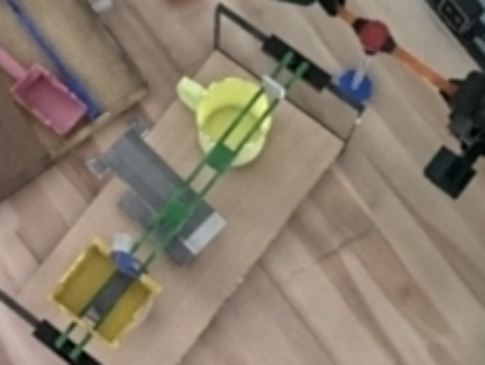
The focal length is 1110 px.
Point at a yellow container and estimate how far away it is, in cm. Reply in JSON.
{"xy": [113, 327], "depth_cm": 112.6}
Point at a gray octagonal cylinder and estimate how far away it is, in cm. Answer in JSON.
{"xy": [138, 166], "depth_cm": 122.2}
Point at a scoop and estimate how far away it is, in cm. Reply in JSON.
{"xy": [43, 88], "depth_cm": 140.4}
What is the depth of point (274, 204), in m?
1.335
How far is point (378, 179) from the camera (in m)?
1.387
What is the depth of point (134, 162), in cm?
122.2
